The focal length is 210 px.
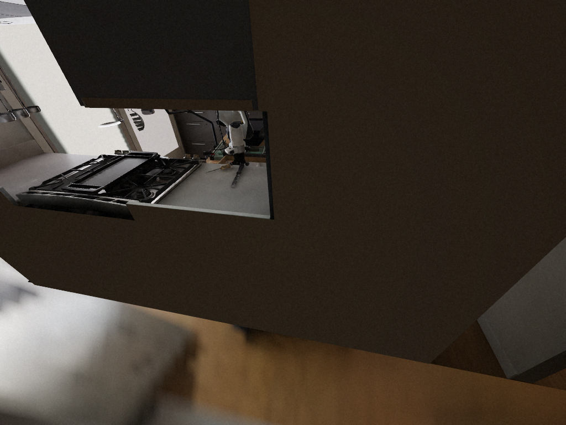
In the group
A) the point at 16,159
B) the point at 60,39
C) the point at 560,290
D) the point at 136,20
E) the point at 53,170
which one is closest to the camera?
the point at 136,20

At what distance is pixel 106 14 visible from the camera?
1.765 ft

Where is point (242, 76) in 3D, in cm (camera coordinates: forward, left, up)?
(56.2, 10.5, 35.6)

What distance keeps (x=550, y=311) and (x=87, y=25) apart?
7.049 ft

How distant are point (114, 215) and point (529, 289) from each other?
2272mm

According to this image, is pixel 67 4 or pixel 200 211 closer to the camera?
pixel 67 4

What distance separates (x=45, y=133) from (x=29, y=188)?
3.136 feet

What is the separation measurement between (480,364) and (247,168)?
1882 millimetres

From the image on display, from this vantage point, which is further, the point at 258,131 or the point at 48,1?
the point at 258,131

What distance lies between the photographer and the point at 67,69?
0.640 metres

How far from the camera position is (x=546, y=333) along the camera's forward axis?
3.528 feet

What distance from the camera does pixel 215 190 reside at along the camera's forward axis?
4.012 feet

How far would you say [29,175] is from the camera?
1.445 metres

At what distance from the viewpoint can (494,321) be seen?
1384 mm

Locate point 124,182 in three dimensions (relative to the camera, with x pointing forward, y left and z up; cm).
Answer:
(123.7, 91.8, 17.4)

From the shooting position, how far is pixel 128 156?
1471 mm

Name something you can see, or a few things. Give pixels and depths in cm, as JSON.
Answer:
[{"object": "range grate", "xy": [184, 161], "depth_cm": 148.7}, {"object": "black griddle", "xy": [100, 178], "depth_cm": 124.6}]

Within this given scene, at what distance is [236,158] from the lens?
147.1 cm
